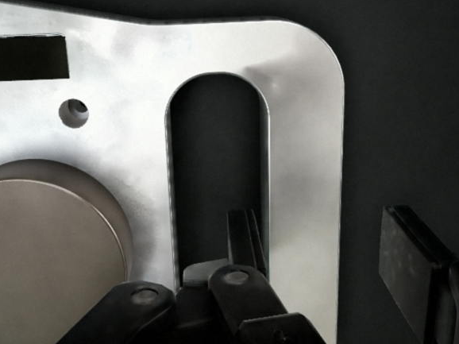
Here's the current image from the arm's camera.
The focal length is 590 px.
Moving straight along its axis, the tool tip reaches the level of the spot at pixel (427, 191) after 1.1in.
The in-plane displacement between the gripper axis and the spot at pixel (433, 124) amounts to 1.6in right and 1.1in up.
Measured at the fingertips, my distance to the spot at pixel (111, 130) is 2.5in.
